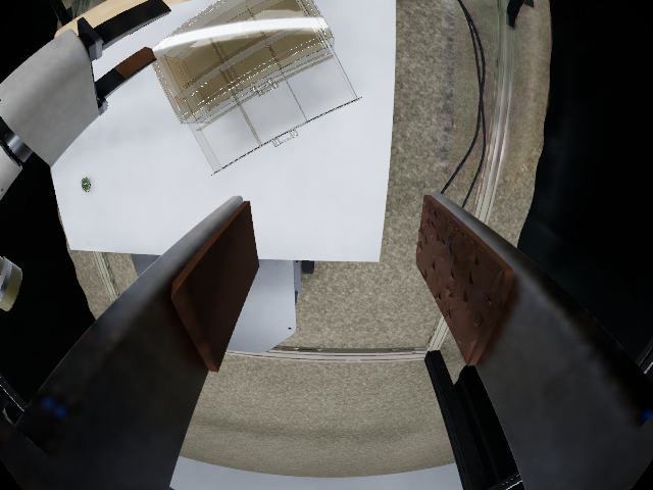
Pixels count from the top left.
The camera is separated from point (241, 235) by 7.3cm.
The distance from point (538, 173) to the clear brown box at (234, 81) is 130.2cm.
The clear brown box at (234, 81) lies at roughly 28.1cm from the camera.
